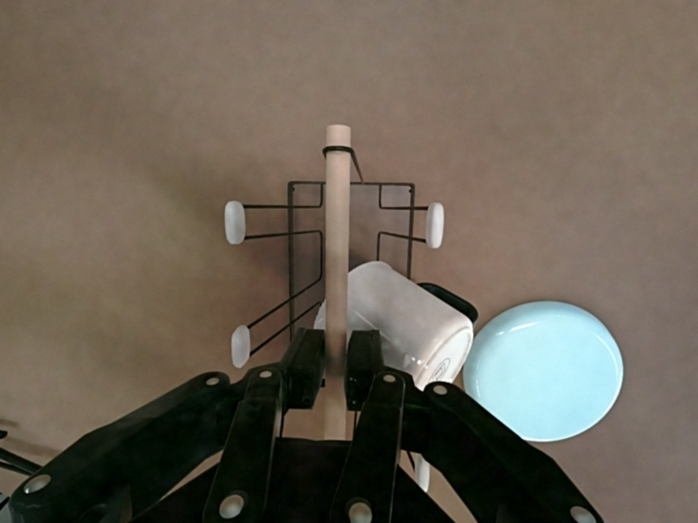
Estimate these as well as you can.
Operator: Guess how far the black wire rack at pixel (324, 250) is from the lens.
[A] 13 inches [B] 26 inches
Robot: A
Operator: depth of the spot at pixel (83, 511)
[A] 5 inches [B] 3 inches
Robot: B
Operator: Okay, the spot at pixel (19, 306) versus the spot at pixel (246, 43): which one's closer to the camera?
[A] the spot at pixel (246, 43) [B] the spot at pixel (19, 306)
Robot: A
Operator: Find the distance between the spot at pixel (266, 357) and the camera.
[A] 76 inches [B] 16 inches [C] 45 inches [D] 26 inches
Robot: B
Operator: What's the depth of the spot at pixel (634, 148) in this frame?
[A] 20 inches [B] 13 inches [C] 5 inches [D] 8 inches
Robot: B
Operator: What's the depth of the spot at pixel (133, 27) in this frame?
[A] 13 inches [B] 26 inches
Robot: A
